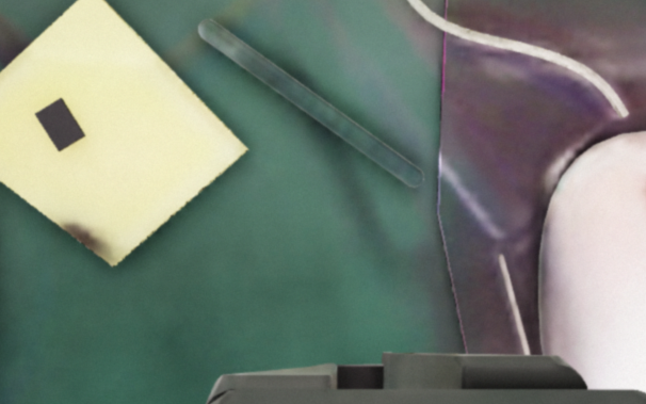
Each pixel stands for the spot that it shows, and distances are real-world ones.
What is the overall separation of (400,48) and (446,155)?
0.041 meters

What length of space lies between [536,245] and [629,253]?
1.23 inches

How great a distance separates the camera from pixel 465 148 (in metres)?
0.191

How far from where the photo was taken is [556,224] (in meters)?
0.182

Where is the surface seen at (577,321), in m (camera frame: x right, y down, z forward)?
(0.084, 0.040, 0.176)

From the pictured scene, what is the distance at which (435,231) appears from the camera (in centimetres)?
19.7

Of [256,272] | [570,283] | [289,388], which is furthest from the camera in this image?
[256,272]

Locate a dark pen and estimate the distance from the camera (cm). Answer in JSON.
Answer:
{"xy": [286, 81], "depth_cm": 18.4}

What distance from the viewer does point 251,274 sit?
0.198 metres

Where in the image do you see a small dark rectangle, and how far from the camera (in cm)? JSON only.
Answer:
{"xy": [63, 133], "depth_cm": 18.6}

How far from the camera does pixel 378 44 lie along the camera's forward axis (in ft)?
0.624

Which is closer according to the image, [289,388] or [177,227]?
[289,388]

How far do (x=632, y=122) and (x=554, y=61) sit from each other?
1.43 inches

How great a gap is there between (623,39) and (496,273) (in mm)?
91

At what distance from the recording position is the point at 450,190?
193 millimetres

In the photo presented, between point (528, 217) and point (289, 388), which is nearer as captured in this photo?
point (289, 388)

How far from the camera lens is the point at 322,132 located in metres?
0.193

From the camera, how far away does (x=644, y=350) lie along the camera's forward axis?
171 mm

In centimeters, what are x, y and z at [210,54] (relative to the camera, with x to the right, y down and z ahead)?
(-3.9, -5.1, 19.0)
